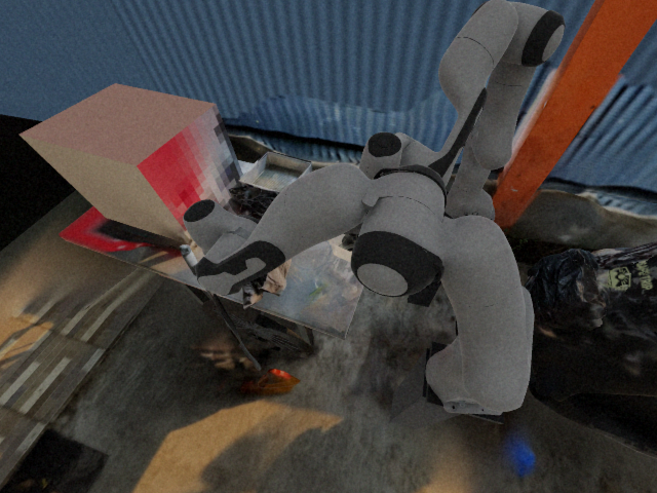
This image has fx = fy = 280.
(1) Which is the more faraway one, the black plastic bag near (561, 287) or the black doormat near (79, 468)? Tell me briefly.
Solution: Probably the black doormat.
(2) Assess if the spot at (331, 201) is at a larger distance from the camera than the spot at (646, 401). Write 1 for yes and 0 for no.
Solution: 0
(3) Compared to the spot at (546, 293), how much farther from the lens is the spot at (634, 432)? Tell me briefly.
Solution: 16.3 centimeters.
(4) Camera distance of the spot at (388, 270)? Tell me briefly.
Solution: I'd estimate 32.4 centimeters.
(5) How far off is the black plastic bag near (561, 287) from the black doormat near (79, 468)? Tell me briefly.
Solution: Estimated: 225.4 centimeters.
(6) How far off is the spot at (552, 324) from whoever took this picture? Tell me briefly.
Solution: It's 88.2 centimeters away.
